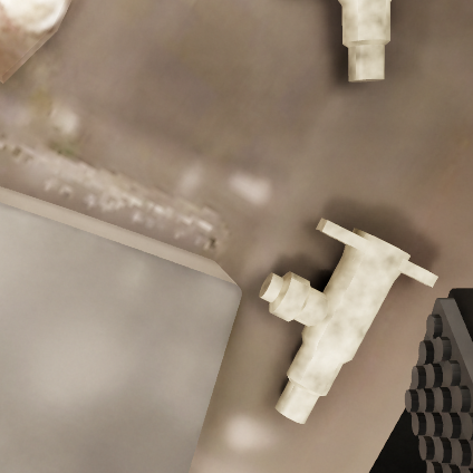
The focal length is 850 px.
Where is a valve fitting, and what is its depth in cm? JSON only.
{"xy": [374, 20], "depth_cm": 19.9}
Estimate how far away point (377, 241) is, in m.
0.205
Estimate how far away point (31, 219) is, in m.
0.173
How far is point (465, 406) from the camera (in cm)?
9.8
